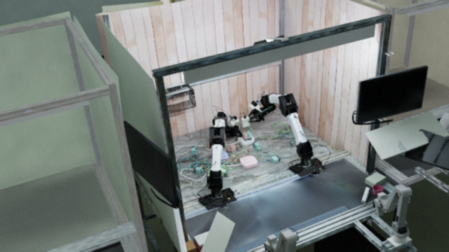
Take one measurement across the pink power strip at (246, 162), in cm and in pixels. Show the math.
True span ≈ 10.8 cm
Endpoints: (240, 164), (256, 160)
Span in the image = √((256 - 240)² + (164 - 160)²) = 16 px
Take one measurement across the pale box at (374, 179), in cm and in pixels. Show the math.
True span ≈ 10.5 cm
Endpoints: (368, 184), (383, 175)
Span in the image = √((383 - 368)² + (184 - 175)²) = 17 px
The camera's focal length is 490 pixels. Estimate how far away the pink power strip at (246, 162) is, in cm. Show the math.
Distance from the camera = focal length × true span / span in the image = 490 × 10.8 / 16 = 330.8 cm
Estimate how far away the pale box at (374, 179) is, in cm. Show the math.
Distance from the camera = focal length × true span / span in the image = 490 × 10.5 / 17 = 302.6 cm
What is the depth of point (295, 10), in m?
3.259
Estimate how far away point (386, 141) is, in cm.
251.1
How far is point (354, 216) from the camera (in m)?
2.581
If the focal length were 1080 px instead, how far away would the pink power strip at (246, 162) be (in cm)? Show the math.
Distance from the camera = focal length × true span / span in the image = 1080 × 10.8 / 16 = 729.0 cm
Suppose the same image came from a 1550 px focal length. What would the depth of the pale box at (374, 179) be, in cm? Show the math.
Distance from the camera = focal length × true span / span in the image = 1550 × 10.5 / 17 = 957.4 cm
